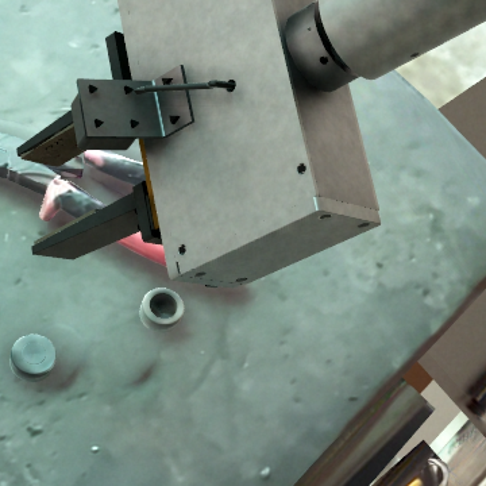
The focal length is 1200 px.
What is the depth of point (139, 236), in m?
0.658
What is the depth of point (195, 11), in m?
0.514
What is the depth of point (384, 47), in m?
0.464
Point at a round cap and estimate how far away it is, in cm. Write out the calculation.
Pixel: (38, 354)
Edge pixels: (33, 334), (33, 382)
Size in the image = 382 - 334 = 48 px
Real size: about 2.4 cm
Distance = focal length * real size / size in the image = 1200 * 2.4 / 48 = 60.0 cm
